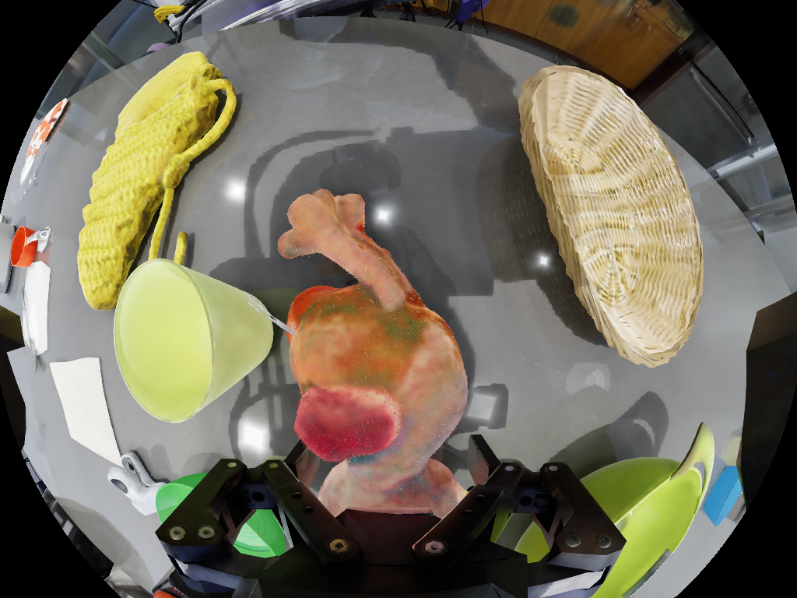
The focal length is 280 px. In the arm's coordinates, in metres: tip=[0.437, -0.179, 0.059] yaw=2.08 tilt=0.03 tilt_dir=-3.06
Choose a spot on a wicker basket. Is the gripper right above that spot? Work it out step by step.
Wicker basket: at (602, 149)
Going straight down, the gripper lands at: (394, 425)
Offset right in the image ≈ 0.182 m
Offset up in the image ≈ 0.217 m
Image right, in the arm's axes = (cos(yaw), sin(yaw)) = (cos(2.08), sin(2.08)) = (-0.487, 0.873)
Image up, in the arm's axes = (-sin(yaw), cos(yaw)) = (-0.873, -0.487)
Move = offset right × image right + offset up × image up = 0.182 × (-0.487, 0.873) + 0.217 × (-0.873, -0.487) = (-0.278, 0.053) m
Goal = tip + move = (0.437, -0.179) + (-0.278, 0.053) = (0.159, -0.126) m
Distance to move = √((-0.278)² + 0.053²) = 0.283 m
Lined up (within 0.02 m)? 0.283 ≥ 0.02, so no
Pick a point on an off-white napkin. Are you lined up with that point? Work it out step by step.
Off-white napkin: at (90, 371)
Going straight down, the gripper lands at: (394, 425)
Offset right in the image ≈ -0.348 m
Offset up in the image ≈ 0.002 m
Image right, in the arm's axes = (cos(yaw), sin(yaw)) = (cos(2.08), sin(2.08)) = (-0.487, 0.873)
Image up, in the arm's axes = (-sin(yaw), cos(yaw)) = (-0.873, -0.487)
Move = offset right × image right + offset up × image up = -0.348 × (-0.487, 0.873) + 0.002 × (-0.873, -0.487) = (0.168, -0.305) m
Goal = tip + move = (0.437, -0.179) + (0.168, -0.305) = (0.605, -0.484) m
Distance to move = √(0.168² + (-0.305)²) = 0.348 m
Lined up (within 0.02 m)? 0.348 ≥ 0.02, so no
